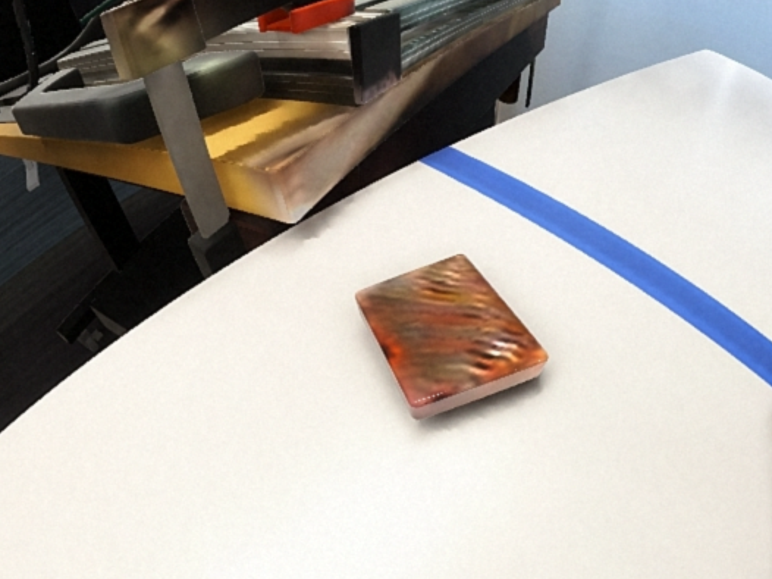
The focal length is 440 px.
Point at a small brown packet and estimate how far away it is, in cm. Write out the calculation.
Pixel: (477, 337)
Opposite edges: (381, 359), (510, 309)
Size in the image = √((510 - 381)² + (359 - 309)²) = 138 px
Actual size ≈ 4.2 cm
Distance from the camera = focal length × actual size / size in the image = 440 × 4.2 / 138 = 13.4 cm
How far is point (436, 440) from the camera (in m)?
0.122
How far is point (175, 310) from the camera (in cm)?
15.6
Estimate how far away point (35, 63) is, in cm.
26.8
